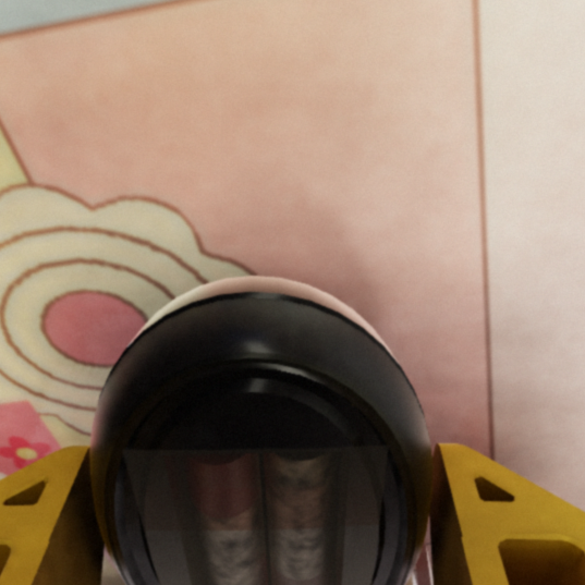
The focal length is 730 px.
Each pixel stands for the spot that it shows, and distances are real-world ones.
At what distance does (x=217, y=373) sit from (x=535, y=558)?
0.05 meters

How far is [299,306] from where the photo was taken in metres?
0.08

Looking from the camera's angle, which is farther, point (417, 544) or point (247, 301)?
point (417, 544)

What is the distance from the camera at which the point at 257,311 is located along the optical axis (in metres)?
0.08

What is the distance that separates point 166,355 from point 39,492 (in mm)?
37

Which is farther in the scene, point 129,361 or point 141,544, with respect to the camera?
point 141,544

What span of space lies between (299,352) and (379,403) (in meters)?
0.01

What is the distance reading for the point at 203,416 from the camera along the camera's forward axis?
85 millimetres

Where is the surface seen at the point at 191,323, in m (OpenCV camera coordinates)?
(-0.011, 0.003, 0.082)

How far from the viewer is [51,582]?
0.303 ft

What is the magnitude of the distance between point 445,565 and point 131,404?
52mm

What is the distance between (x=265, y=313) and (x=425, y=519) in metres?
0.04

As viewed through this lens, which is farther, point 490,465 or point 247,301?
point 490,465

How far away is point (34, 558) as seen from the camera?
0.09m

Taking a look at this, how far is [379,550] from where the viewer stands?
107 millimetres

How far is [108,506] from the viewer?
0.10 meters

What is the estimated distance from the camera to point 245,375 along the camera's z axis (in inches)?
3.25

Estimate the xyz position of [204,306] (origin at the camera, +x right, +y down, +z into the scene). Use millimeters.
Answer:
(-10, 2, 82)

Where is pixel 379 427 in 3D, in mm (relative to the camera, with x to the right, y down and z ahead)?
(10, 16, 87)

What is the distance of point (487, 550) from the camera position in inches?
3.51

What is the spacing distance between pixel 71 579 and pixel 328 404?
46 mm
